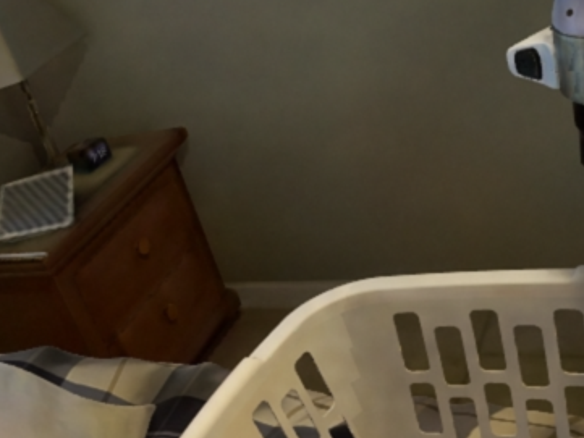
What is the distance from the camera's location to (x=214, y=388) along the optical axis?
1.10 meters

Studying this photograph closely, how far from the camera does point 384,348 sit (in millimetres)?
789

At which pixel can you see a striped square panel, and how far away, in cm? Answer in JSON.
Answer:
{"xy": [47, 212], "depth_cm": 204.9}

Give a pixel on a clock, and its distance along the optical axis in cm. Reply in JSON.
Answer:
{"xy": [88, 151], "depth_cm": 225.7}

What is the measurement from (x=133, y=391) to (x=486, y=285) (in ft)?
2.06

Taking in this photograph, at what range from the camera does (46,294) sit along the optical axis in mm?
1993

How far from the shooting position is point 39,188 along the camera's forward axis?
2.16m

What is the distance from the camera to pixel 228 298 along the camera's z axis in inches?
100.51

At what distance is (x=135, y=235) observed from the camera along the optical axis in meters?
2.20

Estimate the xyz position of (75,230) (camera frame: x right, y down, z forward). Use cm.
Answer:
(-50.2, 2.5, 196.7)

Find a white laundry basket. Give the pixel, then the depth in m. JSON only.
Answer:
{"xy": [338, 348], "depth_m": 0.783}

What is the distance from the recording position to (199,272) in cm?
244.7

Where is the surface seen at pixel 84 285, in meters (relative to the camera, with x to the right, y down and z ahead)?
(-0.496, 0.158, 2.028)

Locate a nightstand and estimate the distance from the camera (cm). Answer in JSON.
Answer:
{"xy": [188, 299], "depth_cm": 239.2}

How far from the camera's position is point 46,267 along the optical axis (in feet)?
6.16

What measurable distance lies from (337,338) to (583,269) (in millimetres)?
212
